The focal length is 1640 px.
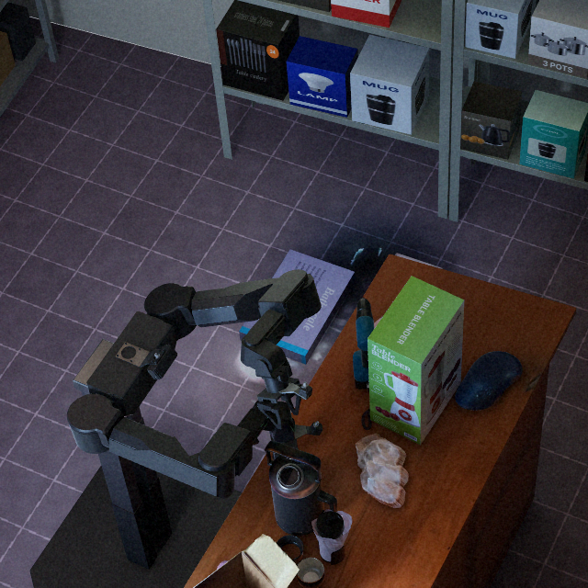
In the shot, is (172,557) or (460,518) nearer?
(460,518)

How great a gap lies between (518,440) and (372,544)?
74.5 centimetres

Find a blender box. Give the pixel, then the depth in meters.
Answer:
(419, 351), 4.231 meters

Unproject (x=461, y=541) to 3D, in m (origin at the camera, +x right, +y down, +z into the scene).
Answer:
(0.472, 0.697, 4.611)

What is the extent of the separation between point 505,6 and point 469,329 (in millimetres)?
1240

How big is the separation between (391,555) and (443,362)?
529mm

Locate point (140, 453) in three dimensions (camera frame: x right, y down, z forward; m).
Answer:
(-0.388, 0.402, 4.129)

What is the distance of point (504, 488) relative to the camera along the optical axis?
16.225 feet

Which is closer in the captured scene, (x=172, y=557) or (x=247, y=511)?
(x=247, y=511)

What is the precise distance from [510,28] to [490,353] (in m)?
1.302

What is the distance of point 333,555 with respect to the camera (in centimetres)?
426.1

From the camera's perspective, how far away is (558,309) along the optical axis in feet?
15.633

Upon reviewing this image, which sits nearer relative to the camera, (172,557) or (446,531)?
(446,531)

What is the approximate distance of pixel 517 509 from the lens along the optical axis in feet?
17.385

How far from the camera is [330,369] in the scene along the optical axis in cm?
468.2

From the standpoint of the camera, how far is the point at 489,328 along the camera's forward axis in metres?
4.738

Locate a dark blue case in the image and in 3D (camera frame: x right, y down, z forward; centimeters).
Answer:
(503, 368), at (59.2, 21.1, 462.2)

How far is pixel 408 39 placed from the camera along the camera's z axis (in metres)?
5.627

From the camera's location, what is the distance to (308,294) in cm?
428.0
